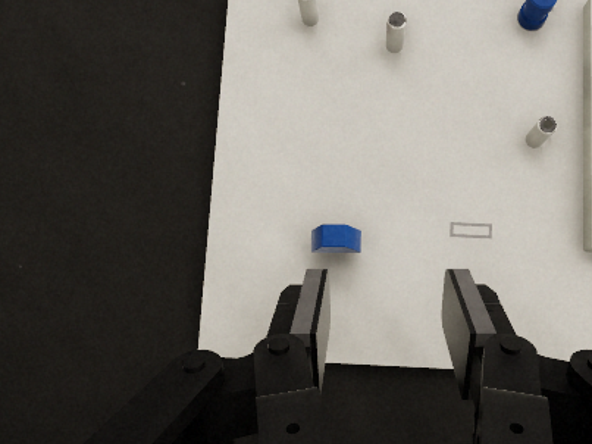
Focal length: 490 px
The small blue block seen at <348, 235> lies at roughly 7 inches from the camera.
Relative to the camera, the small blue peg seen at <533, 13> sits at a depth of 8 inches.
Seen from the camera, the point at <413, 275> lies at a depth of 8 inches.
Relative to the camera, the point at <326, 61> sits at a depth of 9 inches.
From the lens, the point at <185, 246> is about 9 inches away.
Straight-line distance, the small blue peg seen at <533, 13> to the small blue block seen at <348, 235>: 5 inches.
